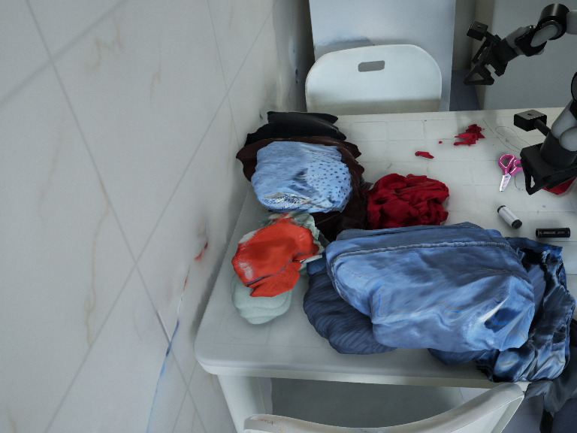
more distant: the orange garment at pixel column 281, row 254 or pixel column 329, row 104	pixel column 329, row 104
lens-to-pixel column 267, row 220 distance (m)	1.067
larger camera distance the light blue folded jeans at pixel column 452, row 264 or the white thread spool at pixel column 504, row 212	white thread spool
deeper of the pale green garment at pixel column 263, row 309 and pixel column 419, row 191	pixel column 419, row 191
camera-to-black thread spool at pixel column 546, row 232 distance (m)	1.033
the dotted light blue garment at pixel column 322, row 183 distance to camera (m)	1.053
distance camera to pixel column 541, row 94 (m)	2.656
